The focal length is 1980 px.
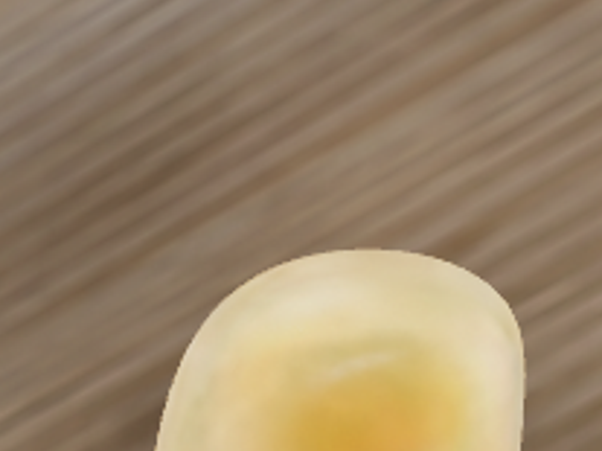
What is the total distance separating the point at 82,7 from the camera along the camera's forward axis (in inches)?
8.48

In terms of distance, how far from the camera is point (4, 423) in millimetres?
229

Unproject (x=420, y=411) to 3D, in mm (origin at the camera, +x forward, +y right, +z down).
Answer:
(159, 10, 15)

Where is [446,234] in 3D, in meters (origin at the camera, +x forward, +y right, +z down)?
(0.221, 0.016, 0.001)

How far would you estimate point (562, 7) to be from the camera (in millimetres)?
214

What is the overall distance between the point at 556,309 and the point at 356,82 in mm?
35

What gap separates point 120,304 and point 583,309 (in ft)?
0.172

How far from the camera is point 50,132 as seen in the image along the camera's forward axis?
219 millimetres

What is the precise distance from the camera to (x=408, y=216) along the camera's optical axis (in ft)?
0.725

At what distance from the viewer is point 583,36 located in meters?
0.215

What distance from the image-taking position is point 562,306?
0.733 feet

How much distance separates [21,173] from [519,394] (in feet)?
0.250

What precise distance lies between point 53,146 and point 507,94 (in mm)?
50

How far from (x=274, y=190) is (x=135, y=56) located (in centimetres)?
2.1

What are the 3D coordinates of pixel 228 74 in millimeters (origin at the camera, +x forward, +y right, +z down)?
(217, -8, -16)

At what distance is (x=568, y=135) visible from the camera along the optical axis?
0.716 feet

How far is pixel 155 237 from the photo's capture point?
0.222 meters
